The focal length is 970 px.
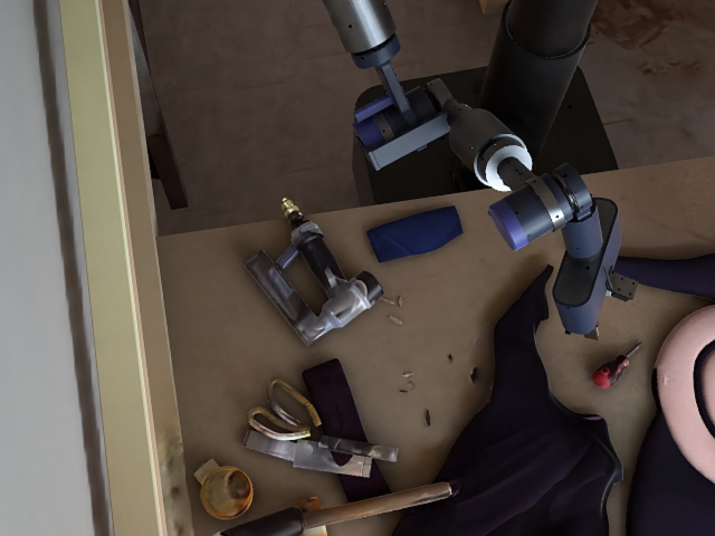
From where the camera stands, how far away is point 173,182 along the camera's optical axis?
250.0cm

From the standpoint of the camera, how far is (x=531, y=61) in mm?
1705

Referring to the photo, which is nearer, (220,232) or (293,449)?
(293,449)

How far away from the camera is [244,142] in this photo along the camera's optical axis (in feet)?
8.937

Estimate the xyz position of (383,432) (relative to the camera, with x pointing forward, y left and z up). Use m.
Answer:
(1.412, -0.038, -0.240)

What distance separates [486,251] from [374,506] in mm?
439

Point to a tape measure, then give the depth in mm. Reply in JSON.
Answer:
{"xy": [228, 500], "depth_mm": 1335}

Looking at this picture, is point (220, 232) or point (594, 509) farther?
point (220, 232)

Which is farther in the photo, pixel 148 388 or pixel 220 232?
pixel 220 232

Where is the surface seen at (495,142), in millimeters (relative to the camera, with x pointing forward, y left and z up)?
(1204, -171, 156)

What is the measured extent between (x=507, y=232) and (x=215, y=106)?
71.97 inches

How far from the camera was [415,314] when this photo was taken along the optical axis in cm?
148.1

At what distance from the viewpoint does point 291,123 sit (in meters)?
2.751

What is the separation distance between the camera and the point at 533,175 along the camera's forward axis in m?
1.139

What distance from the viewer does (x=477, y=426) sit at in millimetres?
1398

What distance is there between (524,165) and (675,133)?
177.3 centimetres

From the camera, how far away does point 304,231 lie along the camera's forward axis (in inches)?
58.13

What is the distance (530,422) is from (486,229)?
0.324m
